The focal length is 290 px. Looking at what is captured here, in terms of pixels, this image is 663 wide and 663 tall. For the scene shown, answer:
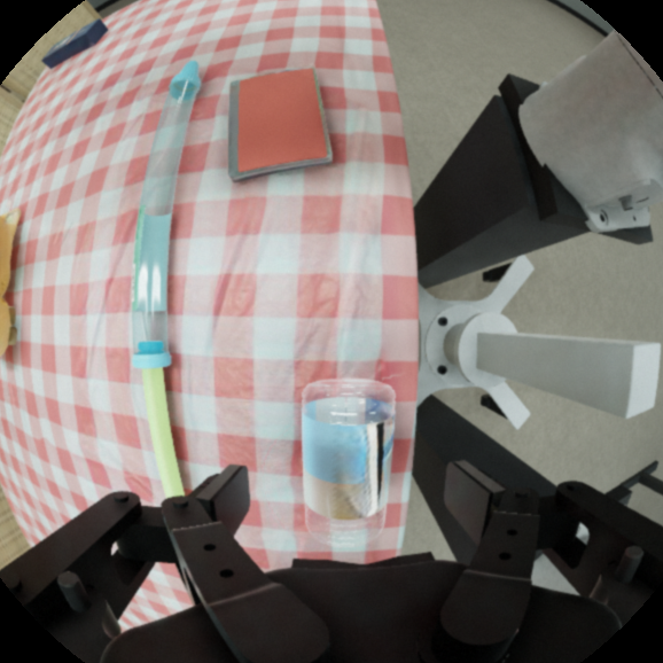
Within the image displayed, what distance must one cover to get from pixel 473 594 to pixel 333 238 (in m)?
0.207

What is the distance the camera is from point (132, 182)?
0.200 metres

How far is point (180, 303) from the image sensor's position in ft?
0.666

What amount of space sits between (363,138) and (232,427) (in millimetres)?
257

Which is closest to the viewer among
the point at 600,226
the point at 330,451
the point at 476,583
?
the point at 476,583

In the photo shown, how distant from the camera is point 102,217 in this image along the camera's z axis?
0.658 ft

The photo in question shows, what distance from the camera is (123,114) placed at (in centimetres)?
19.6

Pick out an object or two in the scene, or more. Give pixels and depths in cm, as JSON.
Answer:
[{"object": "clear empty plastic bottle", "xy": [351, 469], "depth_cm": 14.7}, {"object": "long toy", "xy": [170, 124], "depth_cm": 16.9}]

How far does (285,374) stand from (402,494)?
0.462 ft

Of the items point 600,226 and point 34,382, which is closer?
point 600,226

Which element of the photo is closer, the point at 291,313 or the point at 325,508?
the point at 325,508

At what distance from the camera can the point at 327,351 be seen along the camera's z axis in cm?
20.4

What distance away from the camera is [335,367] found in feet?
0.670

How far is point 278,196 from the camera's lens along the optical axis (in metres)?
0.200

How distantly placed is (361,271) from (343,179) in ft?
0.248

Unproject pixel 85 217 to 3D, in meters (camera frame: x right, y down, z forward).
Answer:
(-0.255, -0.118, 0.201)

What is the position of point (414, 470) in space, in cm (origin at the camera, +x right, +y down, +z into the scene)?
(20.6, 34.5, 62.9)

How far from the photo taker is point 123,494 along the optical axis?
5.8 cm
